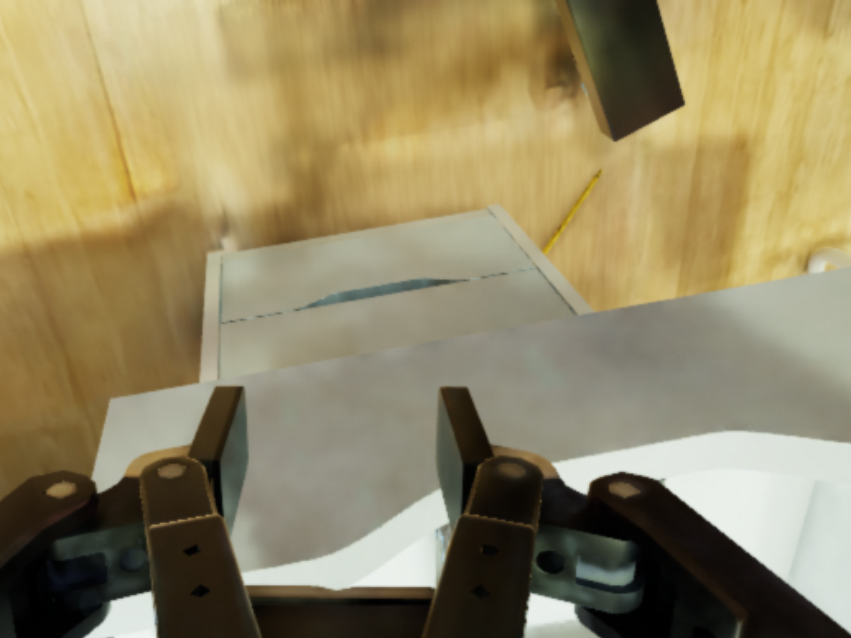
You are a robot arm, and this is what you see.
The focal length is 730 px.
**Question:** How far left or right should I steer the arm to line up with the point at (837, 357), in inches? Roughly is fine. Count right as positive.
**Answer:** +7

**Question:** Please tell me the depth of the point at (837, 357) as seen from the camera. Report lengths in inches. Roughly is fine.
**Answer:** 10

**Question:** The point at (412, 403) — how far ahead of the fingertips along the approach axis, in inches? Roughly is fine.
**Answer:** 3

